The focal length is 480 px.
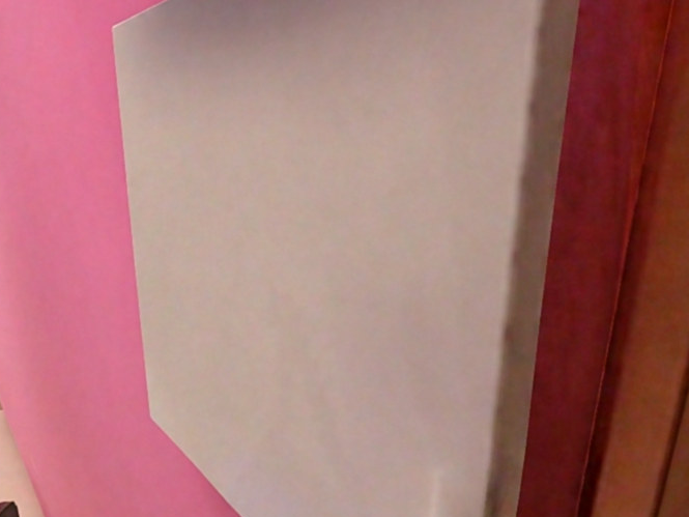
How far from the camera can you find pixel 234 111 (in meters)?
0.179

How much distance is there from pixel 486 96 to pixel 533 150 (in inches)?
0.62

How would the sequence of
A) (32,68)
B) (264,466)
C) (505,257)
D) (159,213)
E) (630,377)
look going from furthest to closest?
1. (32,68)
2. (630,377)
3. (159,213)
4. (264,466)
5. (505,257)

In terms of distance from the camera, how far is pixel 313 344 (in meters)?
0.173

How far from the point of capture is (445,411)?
141mm

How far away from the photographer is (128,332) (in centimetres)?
35.7

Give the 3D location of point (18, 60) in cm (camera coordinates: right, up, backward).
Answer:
(-34.5, 21.0, -44.8)

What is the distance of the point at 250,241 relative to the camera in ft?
0.615

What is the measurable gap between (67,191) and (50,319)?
236 mm

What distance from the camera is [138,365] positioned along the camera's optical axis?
35.5 centimetres

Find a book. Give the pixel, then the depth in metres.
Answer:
(294, 190), 0.165 metres

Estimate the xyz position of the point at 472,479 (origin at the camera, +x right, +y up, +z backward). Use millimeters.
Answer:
(32, -59, -139)

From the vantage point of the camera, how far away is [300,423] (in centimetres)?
18.6

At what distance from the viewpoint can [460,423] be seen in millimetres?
138

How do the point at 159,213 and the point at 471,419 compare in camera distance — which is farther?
the point at 159,213

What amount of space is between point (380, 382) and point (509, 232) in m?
0.062

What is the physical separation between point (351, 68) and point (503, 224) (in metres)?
0.060

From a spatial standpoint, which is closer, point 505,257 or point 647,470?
point 505,257
